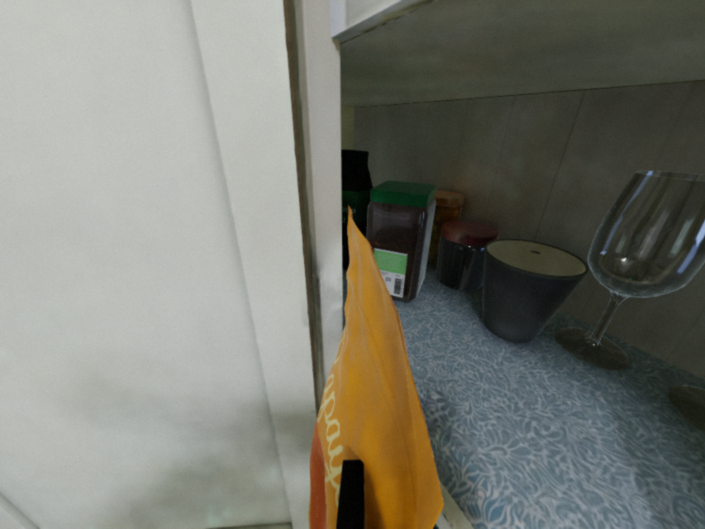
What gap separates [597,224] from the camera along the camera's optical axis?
0.311m

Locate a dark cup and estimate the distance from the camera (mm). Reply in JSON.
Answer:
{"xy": [514, 283], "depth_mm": 269}

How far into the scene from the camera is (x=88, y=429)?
0.265 m

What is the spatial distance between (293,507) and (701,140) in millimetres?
573

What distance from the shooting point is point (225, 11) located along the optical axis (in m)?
0.127

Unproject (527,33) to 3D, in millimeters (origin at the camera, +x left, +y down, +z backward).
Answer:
(-89, -118, -134)

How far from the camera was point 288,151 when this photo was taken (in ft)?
0.508

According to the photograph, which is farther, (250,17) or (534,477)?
(534,477)

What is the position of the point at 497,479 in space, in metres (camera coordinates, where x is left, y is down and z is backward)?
(-0.104, 0.152, -0.189)

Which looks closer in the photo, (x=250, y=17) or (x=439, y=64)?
(x=250, y=17)

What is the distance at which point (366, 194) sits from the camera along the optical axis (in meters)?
0.414

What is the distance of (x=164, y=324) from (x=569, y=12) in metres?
0.299

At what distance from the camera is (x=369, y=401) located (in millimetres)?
96

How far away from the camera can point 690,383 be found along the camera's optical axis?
10.21 inches

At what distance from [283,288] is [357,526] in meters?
0.144

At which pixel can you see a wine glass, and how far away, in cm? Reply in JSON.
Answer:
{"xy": [633, 245], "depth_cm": 22.7}

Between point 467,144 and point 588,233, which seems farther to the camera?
point 467,144

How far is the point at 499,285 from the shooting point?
0.284m

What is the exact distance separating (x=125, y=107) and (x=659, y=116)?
43.7cm
